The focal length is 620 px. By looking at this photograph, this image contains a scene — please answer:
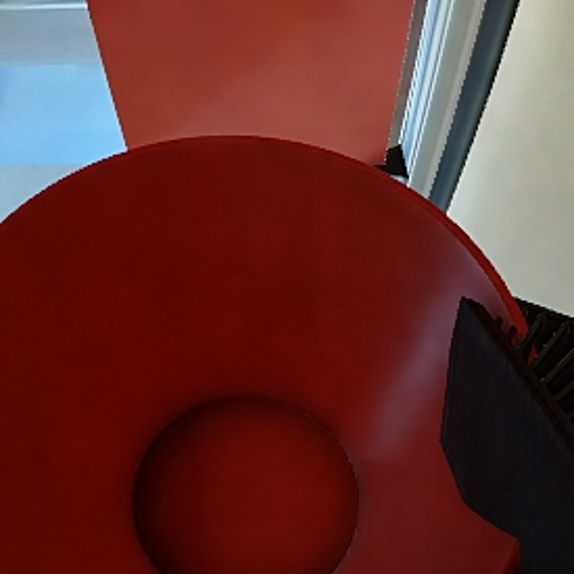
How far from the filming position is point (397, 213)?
0.084 m

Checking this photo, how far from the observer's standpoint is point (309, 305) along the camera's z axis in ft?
0.365

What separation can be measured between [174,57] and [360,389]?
0.521 meters

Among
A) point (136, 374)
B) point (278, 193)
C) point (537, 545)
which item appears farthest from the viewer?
point (136, 374)

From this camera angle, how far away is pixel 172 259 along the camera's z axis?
4.02 inches

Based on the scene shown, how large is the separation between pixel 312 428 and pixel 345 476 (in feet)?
0.046

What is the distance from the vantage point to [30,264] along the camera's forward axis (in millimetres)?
83

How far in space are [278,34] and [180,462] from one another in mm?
486

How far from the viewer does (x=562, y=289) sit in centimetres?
41.0

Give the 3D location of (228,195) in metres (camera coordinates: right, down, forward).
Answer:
(-0.009, -0.014, 0.092)

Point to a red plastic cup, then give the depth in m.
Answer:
[213, 374], 0.137 m

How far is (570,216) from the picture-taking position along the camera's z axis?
0.392m

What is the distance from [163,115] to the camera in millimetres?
638

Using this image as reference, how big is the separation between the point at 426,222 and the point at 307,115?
1.921 ft

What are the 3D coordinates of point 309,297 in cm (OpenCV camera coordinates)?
(0.4, 0.2, 10.9)

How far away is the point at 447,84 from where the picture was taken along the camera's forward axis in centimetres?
55.9

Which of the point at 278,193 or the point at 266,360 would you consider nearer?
the point at 278,193

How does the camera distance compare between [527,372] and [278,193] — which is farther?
[278,193]
